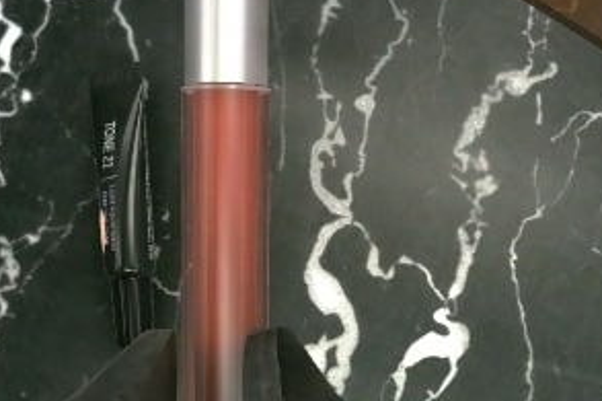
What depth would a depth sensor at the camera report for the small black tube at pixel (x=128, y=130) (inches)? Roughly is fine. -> 11
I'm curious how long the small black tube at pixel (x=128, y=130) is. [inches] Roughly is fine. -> 3
